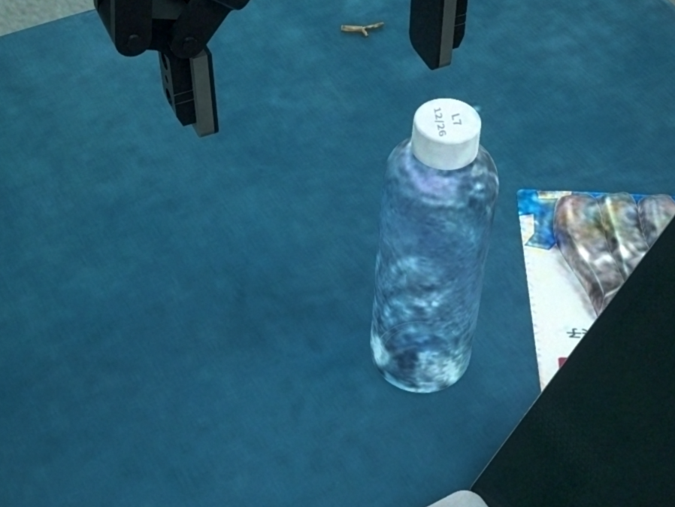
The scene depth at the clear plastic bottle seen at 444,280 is 23.9 inches.
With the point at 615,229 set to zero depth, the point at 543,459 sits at -6.1 inches.
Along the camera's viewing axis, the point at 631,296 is 22.1 inches out.
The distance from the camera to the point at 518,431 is 23.9 inches.
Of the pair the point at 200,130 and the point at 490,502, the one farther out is the point at 490,502.
